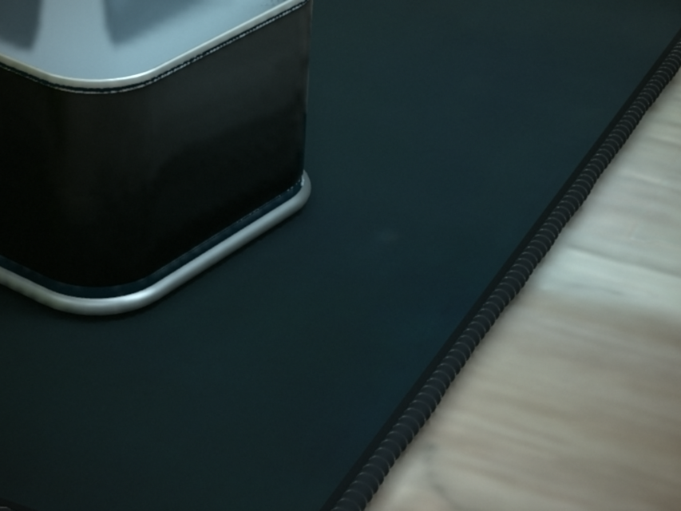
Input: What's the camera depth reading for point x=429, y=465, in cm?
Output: 30.2 centimetres
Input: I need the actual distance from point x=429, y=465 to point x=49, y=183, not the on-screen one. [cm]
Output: 7.4 centimetres
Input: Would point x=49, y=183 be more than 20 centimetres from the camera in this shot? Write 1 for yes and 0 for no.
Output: 1
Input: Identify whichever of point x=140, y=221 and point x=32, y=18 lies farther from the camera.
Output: Point x=32, y=18
